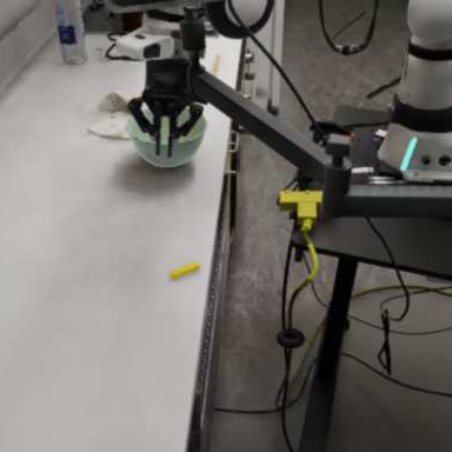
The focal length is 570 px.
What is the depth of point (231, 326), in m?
1.996
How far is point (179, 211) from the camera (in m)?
1.079
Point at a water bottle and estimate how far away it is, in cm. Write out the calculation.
Position in the image: (70, 45)
Edge pixels: (57, 33), (84, 29)
Size in pixels = sqrt((84 - 57)^2 + (33 - 29)^2) = 27 px
Actual size: about 7.4 cm
Depth = focal length * actual size / size in pixels = 570 * 7.4 / 27 = 156.2 cm
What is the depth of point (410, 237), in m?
1.090
